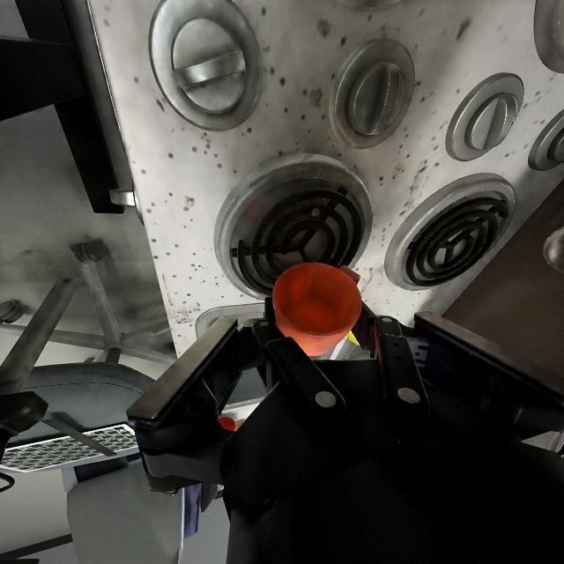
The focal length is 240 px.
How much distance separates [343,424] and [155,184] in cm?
16.1

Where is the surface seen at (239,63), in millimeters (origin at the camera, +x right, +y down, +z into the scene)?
(-19, -99, 108)

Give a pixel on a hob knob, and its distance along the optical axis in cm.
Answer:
(213,47), 10.6 cm

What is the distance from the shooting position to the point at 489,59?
149 millimetres

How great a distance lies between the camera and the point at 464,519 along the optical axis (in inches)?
1.09

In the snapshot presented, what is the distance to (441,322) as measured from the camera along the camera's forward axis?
113mm

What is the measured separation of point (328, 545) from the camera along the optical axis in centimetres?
3.0

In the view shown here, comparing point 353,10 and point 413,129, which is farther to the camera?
point 413,129

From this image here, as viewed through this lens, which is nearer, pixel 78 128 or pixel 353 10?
pixel 353 10

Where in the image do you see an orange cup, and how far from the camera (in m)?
(319, 322), 0.177 m

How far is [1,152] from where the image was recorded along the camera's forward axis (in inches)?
21.16

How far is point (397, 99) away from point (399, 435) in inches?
6.71

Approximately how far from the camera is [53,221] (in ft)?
2.153

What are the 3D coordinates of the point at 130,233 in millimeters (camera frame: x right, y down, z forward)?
(-465, -151, 731)

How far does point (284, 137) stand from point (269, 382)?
142 millimetres

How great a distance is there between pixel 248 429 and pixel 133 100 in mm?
158

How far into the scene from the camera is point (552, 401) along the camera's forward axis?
0.240 feet

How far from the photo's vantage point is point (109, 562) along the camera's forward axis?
0.634 meters

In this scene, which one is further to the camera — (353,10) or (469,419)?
(353,10)
